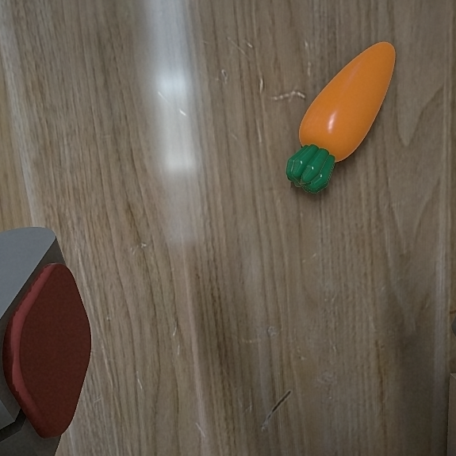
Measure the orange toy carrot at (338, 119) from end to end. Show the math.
Physical span: about 9.1 cm
Edges: (292, 181), (393, 47)
Span in the image = sqrt((393 - 292)^2 + (181 - 47)^2) = 168 px
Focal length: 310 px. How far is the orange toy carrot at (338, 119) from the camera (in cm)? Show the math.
Depth = focal length * physical span / span in the image = 310 * 9.1 / 168 = 16.8 cm
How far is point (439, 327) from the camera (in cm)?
21.6
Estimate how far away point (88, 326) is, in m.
0.083
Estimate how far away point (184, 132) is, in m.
0.204
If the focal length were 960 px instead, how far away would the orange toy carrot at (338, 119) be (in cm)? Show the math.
Depth = focal length * physical span / span in the image = 960 * 9.1 / 168 = 52.0 cm
